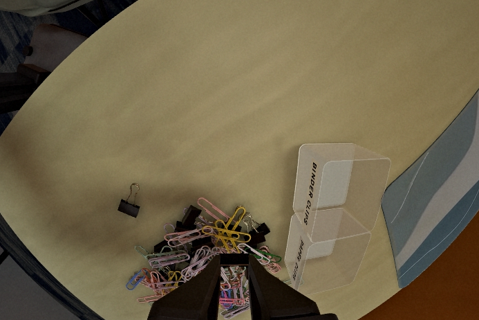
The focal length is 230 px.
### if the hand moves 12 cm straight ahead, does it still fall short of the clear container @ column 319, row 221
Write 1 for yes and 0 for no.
0

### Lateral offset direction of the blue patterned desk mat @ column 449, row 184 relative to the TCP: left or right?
right

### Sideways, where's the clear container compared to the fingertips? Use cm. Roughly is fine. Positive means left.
-8

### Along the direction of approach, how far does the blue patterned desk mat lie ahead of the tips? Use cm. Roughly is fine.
12

